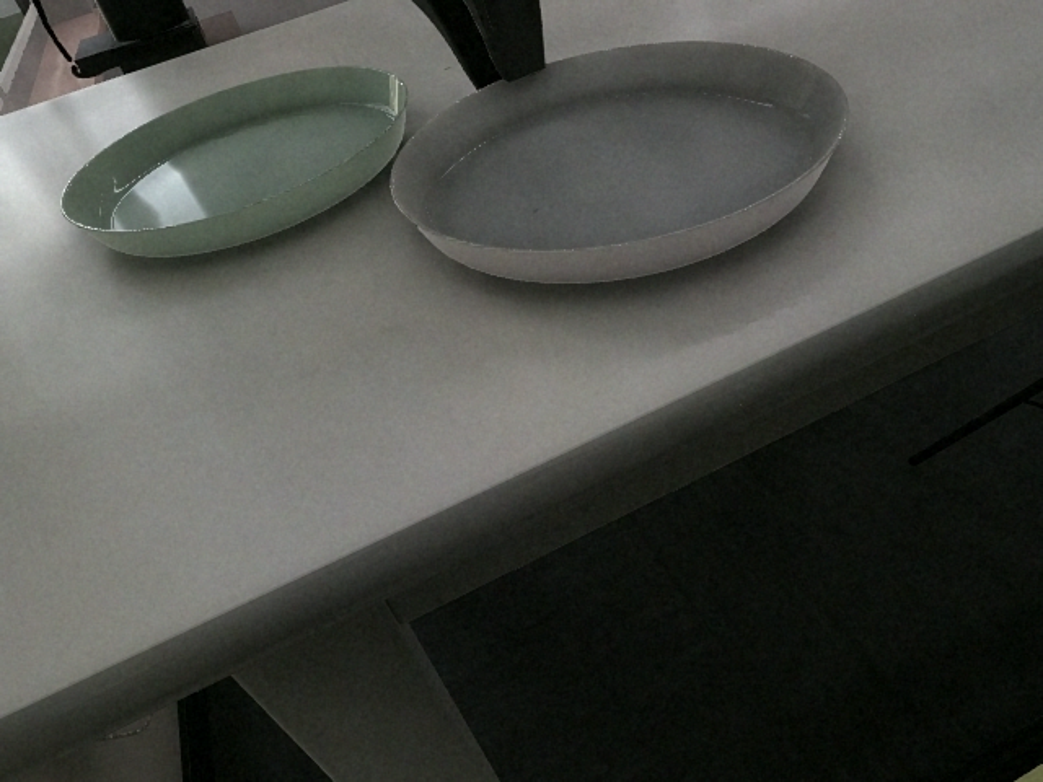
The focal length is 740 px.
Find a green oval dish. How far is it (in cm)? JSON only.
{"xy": [134, 183], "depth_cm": 42.1}
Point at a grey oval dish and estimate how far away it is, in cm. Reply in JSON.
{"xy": [589, 209], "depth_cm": 29.6}
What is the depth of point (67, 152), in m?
0.501
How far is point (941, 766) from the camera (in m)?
0.778
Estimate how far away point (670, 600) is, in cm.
98.0
